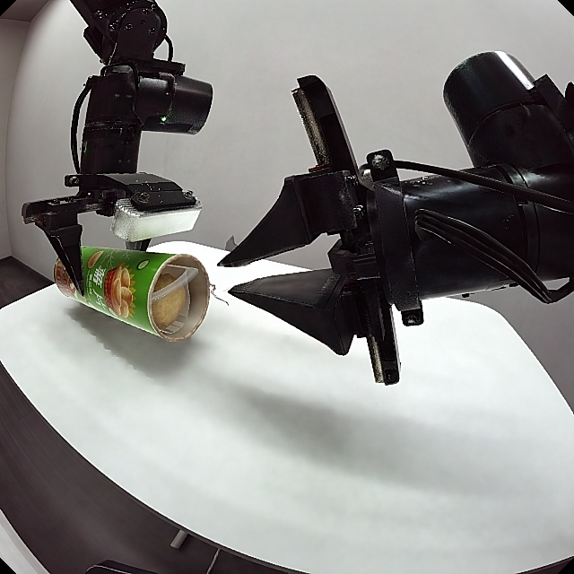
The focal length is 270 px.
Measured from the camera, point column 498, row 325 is 36 cm away.
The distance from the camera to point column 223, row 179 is 85 cm.
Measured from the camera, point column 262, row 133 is 76 cm away.
